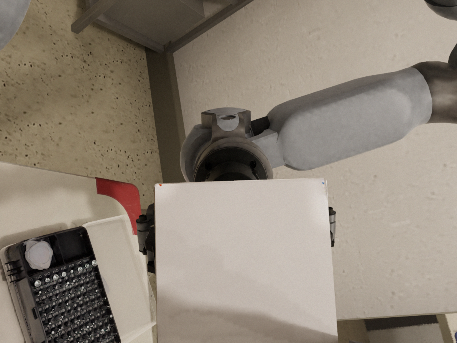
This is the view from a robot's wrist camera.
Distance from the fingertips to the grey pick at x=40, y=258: 14 inches.
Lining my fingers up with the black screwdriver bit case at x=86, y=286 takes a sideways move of 7 inches to the left.
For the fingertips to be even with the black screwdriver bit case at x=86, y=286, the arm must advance 12 inches.
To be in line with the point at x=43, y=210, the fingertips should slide 9 inches to the left.
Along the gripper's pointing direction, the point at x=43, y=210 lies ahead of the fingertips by 13 inches.
